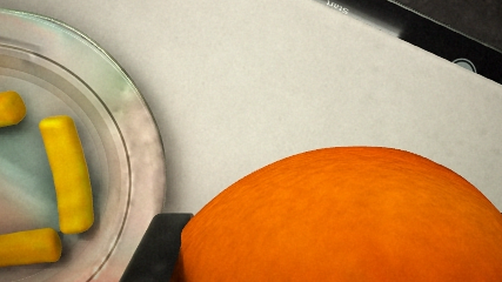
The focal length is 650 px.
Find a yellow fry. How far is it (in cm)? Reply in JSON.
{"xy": [65, 165], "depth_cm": 28.6}
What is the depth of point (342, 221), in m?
0.086
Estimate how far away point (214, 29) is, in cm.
30.6
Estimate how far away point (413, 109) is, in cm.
32.5
